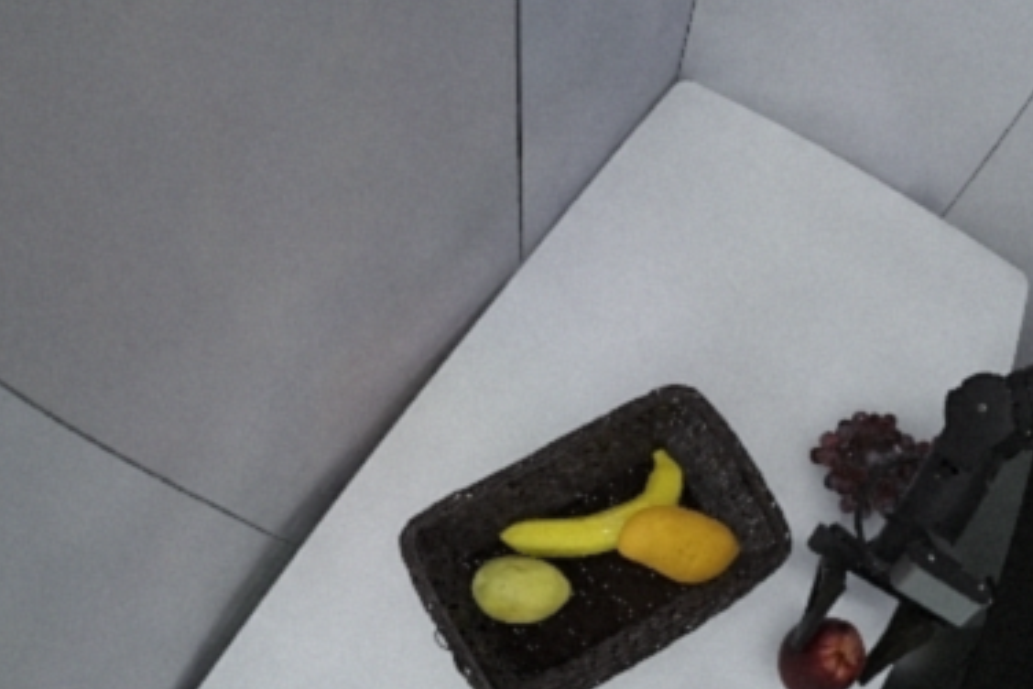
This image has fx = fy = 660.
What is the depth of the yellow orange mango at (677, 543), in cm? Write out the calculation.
Actual size ≈ 6.0 cm
Endpoints: (664, 573), (693, 511)
Size in pixels = √((693 - 664)² + (573 - 511)²) = 68 px
Distance from the camera = focal length × actual size / size in pixels = 660 × 6.0 / 68 = 58.2 cm
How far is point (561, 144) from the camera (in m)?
0.657
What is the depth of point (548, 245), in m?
0.749
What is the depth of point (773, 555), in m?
0.508
